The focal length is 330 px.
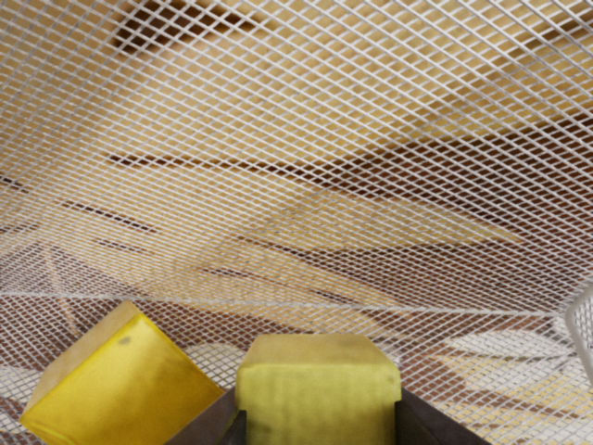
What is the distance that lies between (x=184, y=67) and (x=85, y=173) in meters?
0.04

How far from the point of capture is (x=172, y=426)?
0.08m

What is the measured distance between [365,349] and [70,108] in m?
0.08

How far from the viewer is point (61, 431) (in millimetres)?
68

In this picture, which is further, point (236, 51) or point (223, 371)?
point (223, 371)

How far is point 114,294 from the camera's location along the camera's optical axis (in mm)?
118

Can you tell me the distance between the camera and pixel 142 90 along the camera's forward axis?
0.06 meters

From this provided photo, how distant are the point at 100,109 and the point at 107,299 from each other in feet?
0.26

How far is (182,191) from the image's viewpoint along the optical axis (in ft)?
0.27

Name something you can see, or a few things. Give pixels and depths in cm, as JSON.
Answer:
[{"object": "white mesh basket", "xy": [585, 294], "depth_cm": 9.5}]

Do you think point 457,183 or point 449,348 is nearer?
point 457,183

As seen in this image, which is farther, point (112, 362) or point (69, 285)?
point (69, 285)

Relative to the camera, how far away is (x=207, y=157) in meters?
0.07

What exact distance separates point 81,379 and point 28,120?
0.180ft

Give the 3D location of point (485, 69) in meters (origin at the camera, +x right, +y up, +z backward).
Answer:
(0.033, 0.027, -0.058)

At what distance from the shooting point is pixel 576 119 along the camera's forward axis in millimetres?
64

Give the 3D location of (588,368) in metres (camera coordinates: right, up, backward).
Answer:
(0.081, -0.041, -0.093)

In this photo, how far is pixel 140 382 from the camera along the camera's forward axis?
7.7 cm
